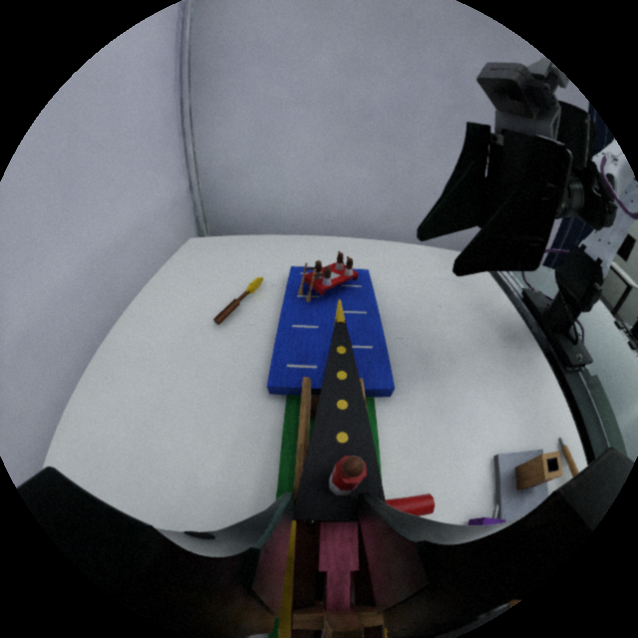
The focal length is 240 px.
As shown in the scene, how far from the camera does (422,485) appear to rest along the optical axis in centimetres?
16.2

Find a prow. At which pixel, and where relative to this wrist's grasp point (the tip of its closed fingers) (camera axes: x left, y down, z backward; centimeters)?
(322, 480), offset (0.1, 0.5, -1.1)

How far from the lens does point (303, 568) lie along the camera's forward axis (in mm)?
76

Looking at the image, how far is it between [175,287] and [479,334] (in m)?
0.495

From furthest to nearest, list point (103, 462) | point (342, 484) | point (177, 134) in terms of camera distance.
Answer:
point (177, 134) → point (103, 462) → point (342, 484)

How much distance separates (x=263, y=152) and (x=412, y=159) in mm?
322

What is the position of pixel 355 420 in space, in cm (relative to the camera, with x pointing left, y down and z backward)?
(-2.2, 6.2, -13.6)

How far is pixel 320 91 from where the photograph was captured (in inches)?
12.72

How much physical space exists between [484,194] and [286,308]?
255 mm

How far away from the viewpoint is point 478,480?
15.6 centimetres

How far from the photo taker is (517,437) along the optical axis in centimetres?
18.2

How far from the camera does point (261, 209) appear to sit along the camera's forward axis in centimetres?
52.0

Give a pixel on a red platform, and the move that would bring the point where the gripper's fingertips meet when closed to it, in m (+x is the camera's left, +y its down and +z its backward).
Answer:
[322,280], offset (-0.002, -0.132, -0.206)

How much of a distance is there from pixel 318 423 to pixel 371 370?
0.114 m

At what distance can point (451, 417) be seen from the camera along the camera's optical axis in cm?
21.1

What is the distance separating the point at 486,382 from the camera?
0.239m

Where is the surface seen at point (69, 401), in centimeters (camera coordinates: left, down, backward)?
(34.0, 11.2, -18.3)

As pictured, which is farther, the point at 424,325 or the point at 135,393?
the point at 424,325

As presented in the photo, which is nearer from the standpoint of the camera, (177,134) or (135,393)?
(135,393)
